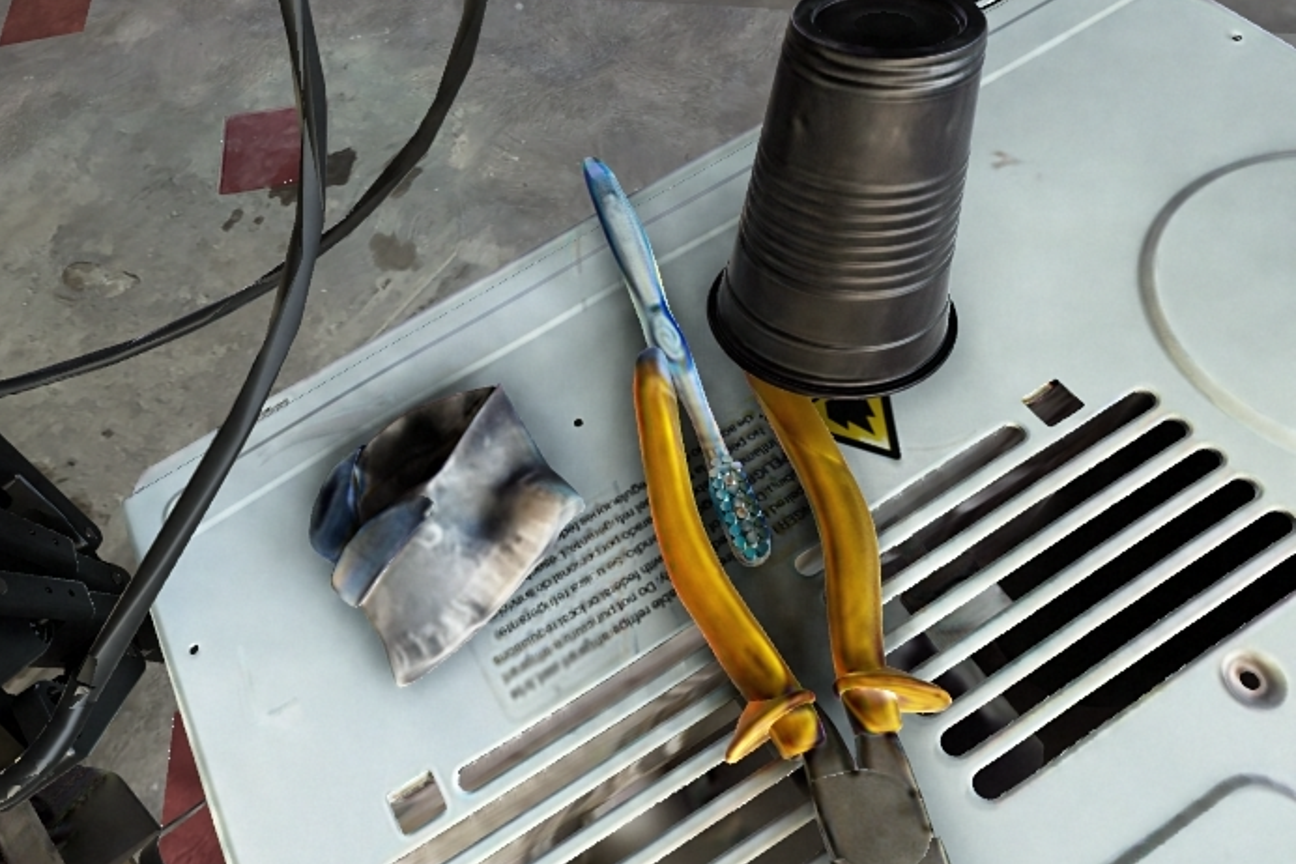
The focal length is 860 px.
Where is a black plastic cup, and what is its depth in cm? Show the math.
Location: (851, 216)
Endpoints: (750, 177), (962, 199)
Size in pixels = √((962 - 750)² + (199 - 177)²) = 213 px
True size ≈ 5.6 cm
Distance = focal length × true size / size in pixels = 860 × 5.6 / 213 = 22.6 cm
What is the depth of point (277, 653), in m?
0.269
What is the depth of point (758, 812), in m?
0.498
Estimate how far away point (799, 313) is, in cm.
24.7
